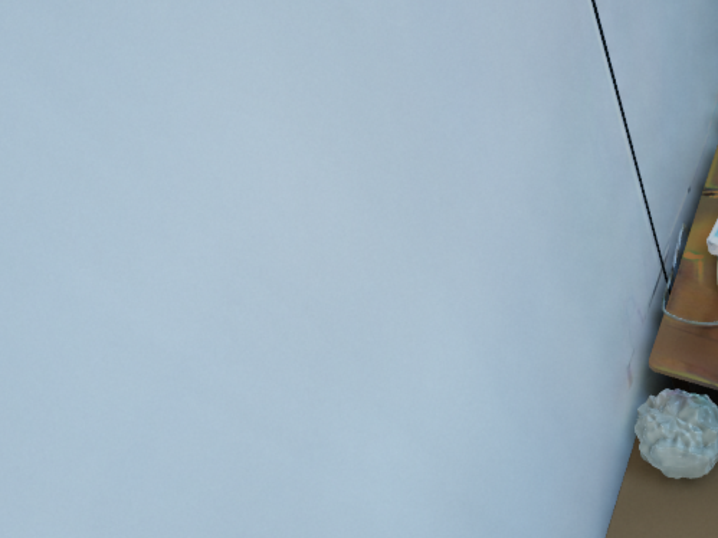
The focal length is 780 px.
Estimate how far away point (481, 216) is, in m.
1.017
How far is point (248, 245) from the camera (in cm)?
68.9
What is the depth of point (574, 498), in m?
1.445
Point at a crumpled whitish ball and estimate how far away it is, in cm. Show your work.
Location: (681, 417)
Edge pixels: (680, 389), (680, 477)
Size in the image = 477 - 389 = 88 px
True size ≈ 17.3 cm
Depth = focal length * true size / size in the image = 780 * 17.3 / 88 = 153.3 cm
